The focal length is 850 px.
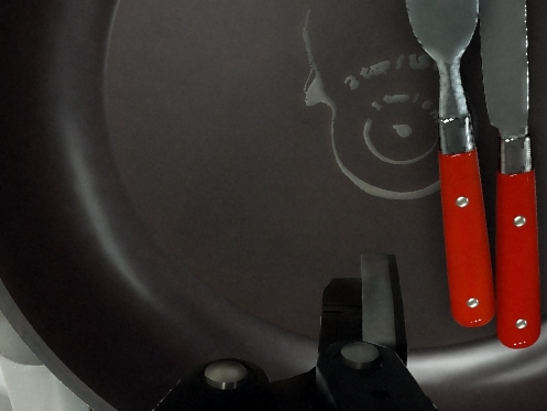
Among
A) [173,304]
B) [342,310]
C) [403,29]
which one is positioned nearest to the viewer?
[342,310]

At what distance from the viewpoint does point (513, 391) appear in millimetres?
370

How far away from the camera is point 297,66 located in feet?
1.031

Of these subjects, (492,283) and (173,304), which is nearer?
(492,283)

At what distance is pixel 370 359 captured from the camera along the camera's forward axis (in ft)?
0.383

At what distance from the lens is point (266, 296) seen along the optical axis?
0.371m

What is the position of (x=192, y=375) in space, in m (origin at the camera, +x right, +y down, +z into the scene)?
(-0.011, 0.023, 0.116)

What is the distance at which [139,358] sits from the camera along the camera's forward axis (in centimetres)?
35.7

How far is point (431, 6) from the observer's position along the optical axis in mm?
283

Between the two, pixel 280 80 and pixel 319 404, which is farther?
pixel 280 80

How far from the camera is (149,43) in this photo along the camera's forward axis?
1.035 feet

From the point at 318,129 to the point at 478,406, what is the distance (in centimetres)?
14.6

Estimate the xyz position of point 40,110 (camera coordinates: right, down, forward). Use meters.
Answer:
(-0.086, -0.035, 0.320)

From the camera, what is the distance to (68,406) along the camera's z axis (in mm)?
369

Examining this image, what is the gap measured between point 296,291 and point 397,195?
0.211 feet

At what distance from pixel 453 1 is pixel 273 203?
11.0cm

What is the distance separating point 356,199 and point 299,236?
0.095 feet
